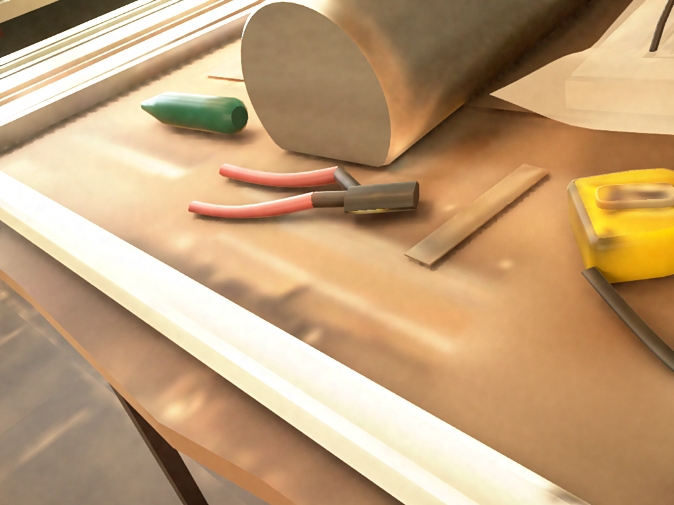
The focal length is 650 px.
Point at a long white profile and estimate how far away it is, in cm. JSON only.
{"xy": [336, 392], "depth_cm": 23.8}
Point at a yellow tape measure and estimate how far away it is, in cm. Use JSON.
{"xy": [614, 227], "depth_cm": 28.9}
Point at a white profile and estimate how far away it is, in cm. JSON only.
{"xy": [91, 46], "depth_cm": 85.6}
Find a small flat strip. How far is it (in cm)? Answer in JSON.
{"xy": [460, 225], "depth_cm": 35.3}
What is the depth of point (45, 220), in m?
0.407
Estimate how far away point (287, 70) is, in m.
0.431
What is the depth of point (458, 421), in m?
0.252
